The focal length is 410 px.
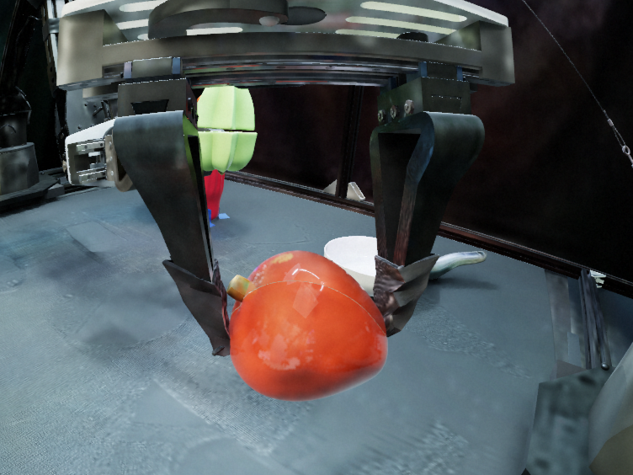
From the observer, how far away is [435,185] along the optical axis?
0.410 feet

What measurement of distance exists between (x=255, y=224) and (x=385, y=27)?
475mm

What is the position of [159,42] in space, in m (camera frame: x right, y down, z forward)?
(-0.044, -0.056, 0.101)

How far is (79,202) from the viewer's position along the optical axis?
2.058 ft

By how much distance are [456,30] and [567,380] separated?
244mm

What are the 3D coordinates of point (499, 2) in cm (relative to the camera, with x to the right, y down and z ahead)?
(27.8, -37.0, 51.5)

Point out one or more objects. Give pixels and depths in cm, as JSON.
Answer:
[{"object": "green toy star fruit", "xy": [231, 146], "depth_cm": 28.0}, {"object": "red fruit", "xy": [296, 264], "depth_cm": 12.5}]

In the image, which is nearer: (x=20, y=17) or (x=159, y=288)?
(x=159, y=288)

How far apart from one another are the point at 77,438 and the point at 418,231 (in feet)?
0.736

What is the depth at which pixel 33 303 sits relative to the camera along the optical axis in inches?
12.63

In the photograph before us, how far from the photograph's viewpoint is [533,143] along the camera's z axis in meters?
0.546

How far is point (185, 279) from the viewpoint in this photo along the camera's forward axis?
4.59 inches

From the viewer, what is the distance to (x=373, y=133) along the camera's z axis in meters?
0.161

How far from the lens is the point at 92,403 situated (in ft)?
0.732

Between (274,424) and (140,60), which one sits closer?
(140,60)

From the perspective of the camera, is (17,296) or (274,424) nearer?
(274,424)

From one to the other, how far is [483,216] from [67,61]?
622 mm

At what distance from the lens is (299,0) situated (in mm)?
110
